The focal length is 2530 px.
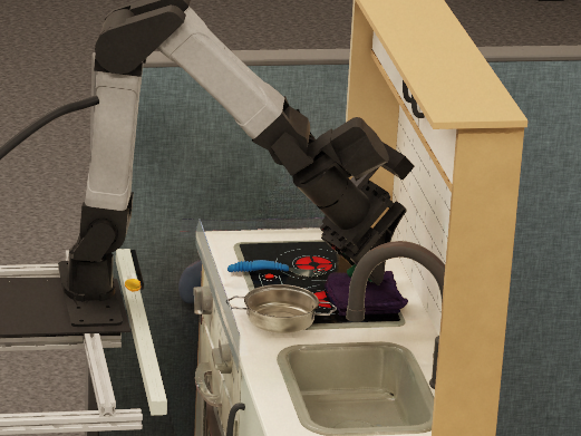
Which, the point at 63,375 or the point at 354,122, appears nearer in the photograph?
the point at 354,122

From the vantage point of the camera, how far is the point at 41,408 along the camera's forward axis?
4.498 metres

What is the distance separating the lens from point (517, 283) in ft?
12.788

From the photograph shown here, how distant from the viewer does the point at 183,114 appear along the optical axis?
3685mm

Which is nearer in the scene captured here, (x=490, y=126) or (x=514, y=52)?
(x=490, y=126)

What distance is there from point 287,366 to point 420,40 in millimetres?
459

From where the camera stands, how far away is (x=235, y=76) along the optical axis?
3.288m

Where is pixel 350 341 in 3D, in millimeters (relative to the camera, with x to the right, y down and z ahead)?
(80, 165, 3374)

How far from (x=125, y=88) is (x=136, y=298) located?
32.1 cm

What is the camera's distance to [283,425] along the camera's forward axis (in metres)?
3.152

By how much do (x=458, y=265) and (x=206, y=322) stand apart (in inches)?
27.76

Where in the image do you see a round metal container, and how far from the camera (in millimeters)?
[292,301], 3449 millimeters

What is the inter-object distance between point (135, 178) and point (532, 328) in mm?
682

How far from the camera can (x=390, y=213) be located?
3406 mm

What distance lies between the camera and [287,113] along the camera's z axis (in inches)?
131.18

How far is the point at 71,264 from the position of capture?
3.414m

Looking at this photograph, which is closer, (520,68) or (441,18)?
(441,18)

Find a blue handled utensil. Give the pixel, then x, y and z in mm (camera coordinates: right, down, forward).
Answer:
[239,268], at (-72, 70, 3537)

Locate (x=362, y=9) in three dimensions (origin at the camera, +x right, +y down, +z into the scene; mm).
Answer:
(95, -273, 3307)
